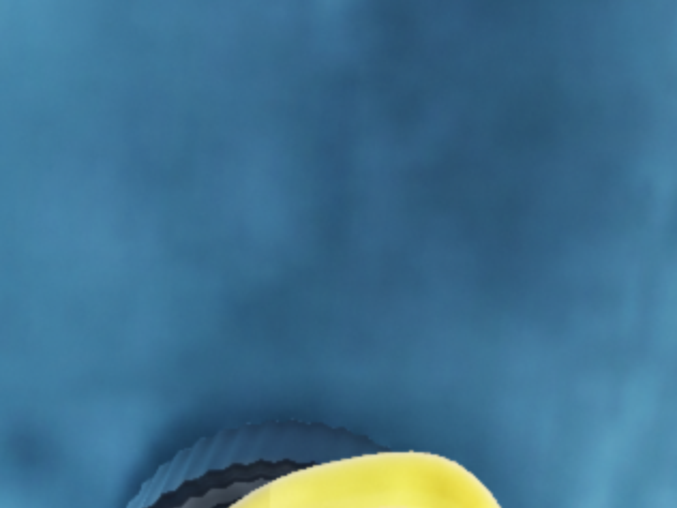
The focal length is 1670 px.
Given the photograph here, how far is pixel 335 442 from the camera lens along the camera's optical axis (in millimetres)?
177

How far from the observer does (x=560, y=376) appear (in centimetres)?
18.1

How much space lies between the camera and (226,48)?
17.6 centimetres

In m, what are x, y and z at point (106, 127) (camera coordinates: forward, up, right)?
(0.178, 0.013, -0.024)

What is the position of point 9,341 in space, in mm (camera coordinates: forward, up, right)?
(183, -10, -36)

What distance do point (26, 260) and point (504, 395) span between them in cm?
5.4

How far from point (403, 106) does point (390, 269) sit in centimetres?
1.8

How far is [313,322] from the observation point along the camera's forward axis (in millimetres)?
181

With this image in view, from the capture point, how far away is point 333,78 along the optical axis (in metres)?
0.18

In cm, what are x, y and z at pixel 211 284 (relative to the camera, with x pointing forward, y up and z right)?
(18.1, -0.3, -1.4)

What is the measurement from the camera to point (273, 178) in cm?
17.8

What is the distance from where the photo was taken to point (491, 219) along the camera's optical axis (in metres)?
0.18

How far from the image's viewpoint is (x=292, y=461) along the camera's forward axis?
16.9 cm

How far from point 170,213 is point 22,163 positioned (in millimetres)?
16

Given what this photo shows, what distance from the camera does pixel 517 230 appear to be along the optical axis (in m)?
0.18
